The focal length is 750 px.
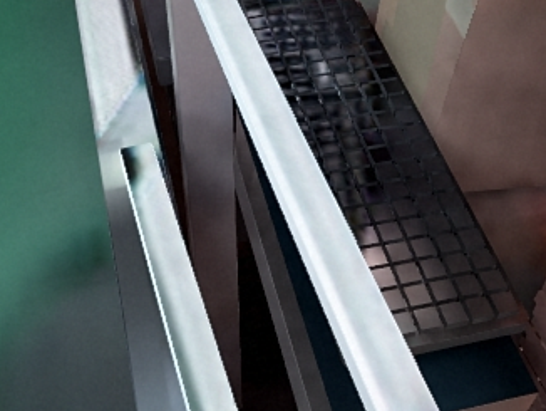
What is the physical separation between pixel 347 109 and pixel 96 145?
225 millimetres

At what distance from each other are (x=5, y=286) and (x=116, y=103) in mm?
195

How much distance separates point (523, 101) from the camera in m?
0.61

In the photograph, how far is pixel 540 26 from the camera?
0.54 meters

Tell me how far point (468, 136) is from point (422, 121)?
40mm

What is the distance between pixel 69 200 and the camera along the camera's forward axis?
2.041ft

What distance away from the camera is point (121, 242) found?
0.57 metres

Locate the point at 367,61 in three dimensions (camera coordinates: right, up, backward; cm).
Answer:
(8.7, 13.3, -69.2)

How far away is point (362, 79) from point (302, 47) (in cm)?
6.8

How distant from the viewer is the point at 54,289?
566 millimetres

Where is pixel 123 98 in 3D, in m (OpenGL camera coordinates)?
(-0.136, 0.097, -0.673)

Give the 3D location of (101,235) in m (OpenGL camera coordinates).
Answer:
(-0.138, -0.024, -0.600)

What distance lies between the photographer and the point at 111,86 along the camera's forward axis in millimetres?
684

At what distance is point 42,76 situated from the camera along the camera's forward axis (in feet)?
2.36

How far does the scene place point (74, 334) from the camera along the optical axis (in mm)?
542

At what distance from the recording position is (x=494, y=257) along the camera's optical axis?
0.56m
